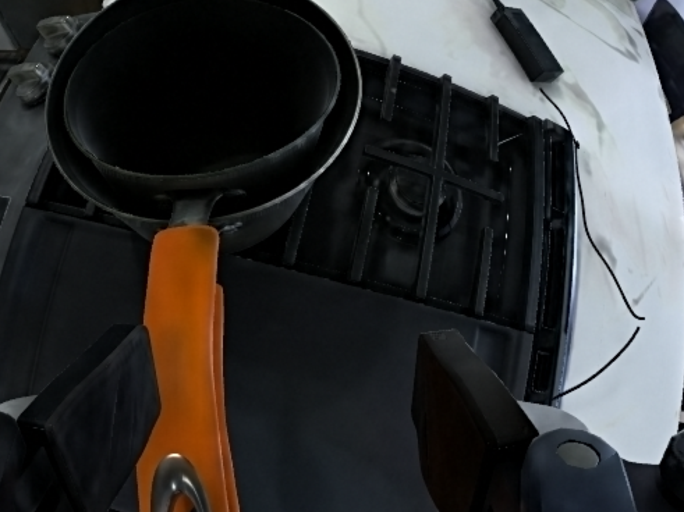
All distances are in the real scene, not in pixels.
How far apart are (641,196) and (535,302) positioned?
0.330m

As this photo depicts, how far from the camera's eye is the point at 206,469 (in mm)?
107

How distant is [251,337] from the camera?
0.316 metres

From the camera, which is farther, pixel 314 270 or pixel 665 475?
pixel 314 270

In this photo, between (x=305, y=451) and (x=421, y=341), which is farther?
(x=305, y=451)

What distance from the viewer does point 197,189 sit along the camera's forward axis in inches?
8.00

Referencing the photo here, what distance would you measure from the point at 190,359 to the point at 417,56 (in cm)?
46.1

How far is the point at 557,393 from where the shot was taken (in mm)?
375

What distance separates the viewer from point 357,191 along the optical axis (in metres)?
0.421

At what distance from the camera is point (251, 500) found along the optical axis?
283mm

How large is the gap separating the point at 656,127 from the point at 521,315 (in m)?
0.536

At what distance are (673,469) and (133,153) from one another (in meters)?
0.358

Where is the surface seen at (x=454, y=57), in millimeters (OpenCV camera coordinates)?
(145, -255, 479)

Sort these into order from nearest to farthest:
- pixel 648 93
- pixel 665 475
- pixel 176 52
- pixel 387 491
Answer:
pixel 665 475 → pixel 176 52 → pixel 387 491 → pixel 648 93

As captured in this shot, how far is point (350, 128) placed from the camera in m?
0.226

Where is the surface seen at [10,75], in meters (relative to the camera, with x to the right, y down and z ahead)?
(-0.348, -0.208, 0.318)

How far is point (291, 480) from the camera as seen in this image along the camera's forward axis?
0.295 metres

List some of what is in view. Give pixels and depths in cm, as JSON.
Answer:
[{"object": "black power adapter", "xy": [514, 29], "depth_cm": 48.8}, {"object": "smaller saucepan", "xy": [202, 139], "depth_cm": 33.5}]
